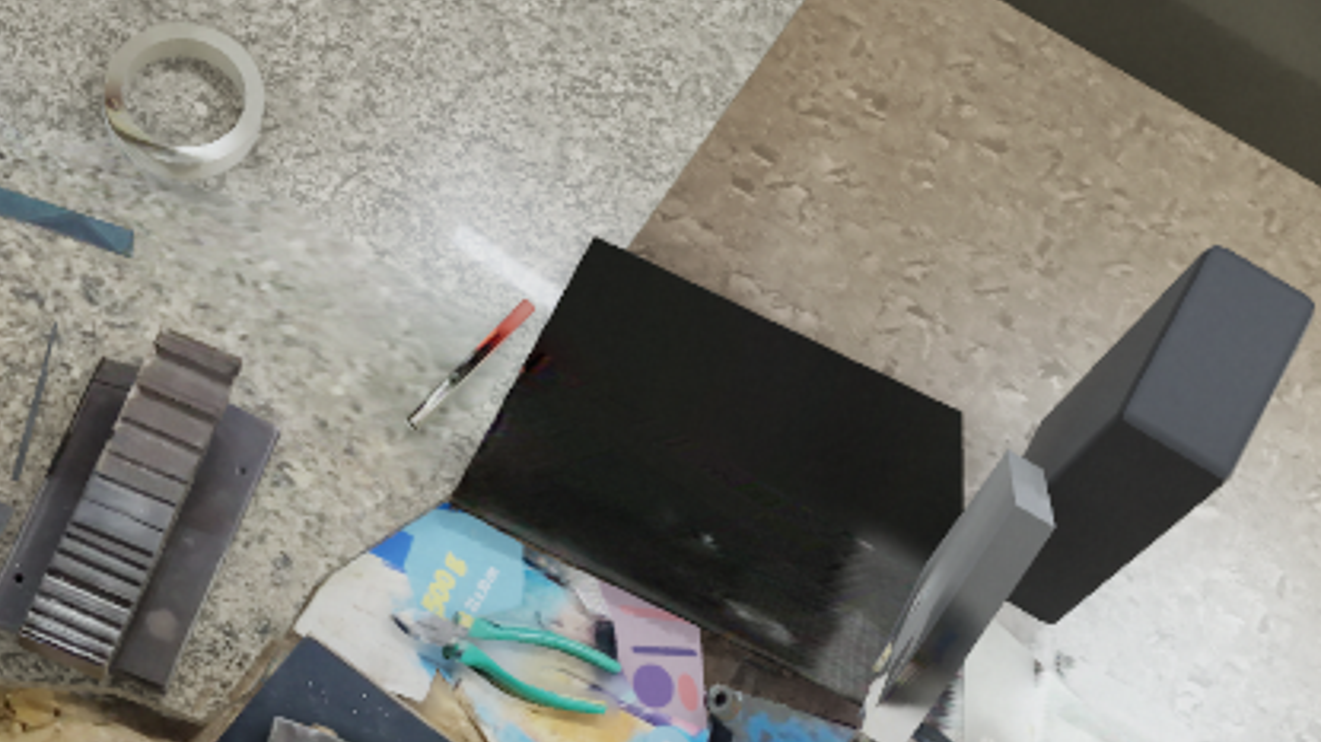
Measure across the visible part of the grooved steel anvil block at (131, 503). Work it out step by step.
Physical size ≈ 12.6 cm
Opposite edges: (47, 466), (232, 547)
Size in the image = √((232 − 47)² + (547 − 466)²) = 202 px
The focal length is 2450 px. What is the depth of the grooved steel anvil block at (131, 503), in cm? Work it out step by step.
Depth = focal length × physical size ÷ size in the image = 2450 × 12.6 ÷ 202 = 152.8 cm
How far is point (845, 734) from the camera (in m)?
1.56
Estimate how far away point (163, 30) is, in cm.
162.8
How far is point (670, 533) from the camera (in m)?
1.58
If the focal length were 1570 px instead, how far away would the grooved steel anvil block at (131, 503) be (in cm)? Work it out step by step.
Depth = focal length × physical size ÷ size in the image = 1570 × 12.6 ÷ 202 = 97.9 cm
